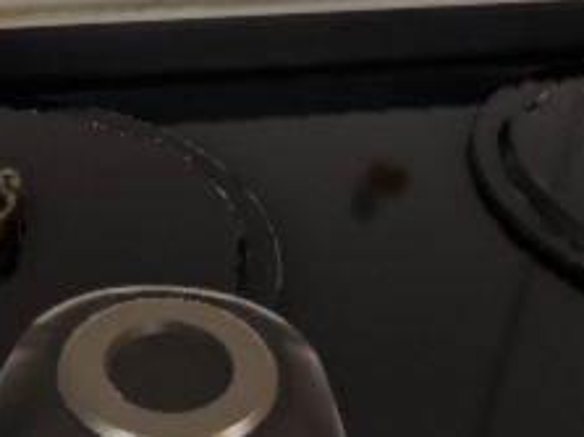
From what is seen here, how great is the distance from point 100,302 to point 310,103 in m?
0.35

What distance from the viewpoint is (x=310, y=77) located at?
438 millimetres

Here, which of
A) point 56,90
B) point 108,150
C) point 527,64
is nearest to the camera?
point 108,150

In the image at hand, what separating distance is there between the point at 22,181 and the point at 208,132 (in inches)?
2.84

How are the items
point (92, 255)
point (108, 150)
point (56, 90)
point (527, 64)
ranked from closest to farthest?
1. point (92, 255)
2. point (108, 150)
3. point (56, 90)
4. point (527, 64)

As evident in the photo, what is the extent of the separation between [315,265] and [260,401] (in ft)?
0.90

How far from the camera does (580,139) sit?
1.326 ft

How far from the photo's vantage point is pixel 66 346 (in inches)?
2.98

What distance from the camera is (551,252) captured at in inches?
14.17

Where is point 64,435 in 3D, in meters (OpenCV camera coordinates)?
(-0.013, 0.012, 0.071)

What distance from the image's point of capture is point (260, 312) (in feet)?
0.27

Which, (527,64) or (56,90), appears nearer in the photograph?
(56,90)

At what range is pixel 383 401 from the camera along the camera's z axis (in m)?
0.30

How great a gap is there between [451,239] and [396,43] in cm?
10.3

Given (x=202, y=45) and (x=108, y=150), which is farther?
(x=202, y=45)

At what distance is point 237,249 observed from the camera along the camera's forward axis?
33.5 centimetres

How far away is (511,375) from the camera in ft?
1.04

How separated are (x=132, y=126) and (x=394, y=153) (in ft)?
0.27

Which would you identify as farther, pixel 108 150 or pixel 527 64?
pixel 527 64

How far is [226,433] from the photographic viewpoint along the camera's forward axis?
0.234 ft

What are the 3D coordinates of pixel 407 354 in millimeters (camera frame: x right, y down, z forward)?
(28, 34, 320)

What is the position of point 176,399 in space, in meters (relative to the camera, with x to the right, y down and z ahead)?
(-0.007, 0.011, 0.074)
